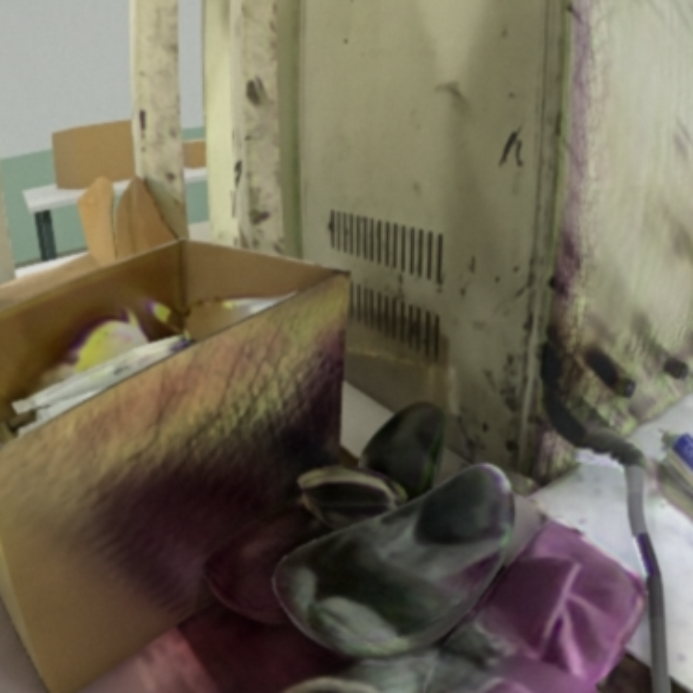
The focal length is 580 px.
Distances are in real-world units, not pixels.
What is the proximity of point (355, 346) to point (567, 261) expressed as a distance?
0.696ft

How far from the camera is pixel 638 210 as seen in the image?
309 millimetres

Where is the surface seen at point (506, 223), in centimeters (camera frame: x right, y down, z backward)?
(8.3, -6.5, -29.4)

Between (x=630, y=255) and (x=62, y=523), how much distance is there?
329 millimetres

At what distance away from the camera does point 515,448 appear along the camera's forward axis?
1.067ft

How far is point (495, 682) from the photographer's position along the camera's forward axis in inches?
8.15

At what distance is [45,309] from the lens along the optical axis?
0.334m

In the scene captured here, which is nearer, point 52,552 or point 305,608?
point 52,552

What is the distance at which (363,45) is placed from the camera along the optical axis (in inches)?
14.45

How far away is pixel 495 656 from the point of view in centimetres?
21.7

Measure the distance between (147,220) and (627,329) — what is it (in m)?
0.354

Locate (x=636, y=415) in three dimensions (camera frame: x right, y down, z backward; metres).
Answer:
(0.207, 0.049, -0.380)

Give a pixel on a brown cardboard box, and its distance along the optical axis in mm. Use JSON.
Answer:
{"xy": [173, 480], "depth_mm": 247}

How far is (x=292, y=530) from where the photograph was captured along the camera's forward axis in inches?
11.06

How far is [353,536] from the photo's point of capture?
254mm

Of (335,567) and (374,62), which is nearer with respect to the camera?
(335,567)

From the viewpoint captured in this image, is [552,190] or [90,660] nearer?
[90,660]

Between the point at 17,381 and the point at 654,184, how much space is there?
0.413 metres
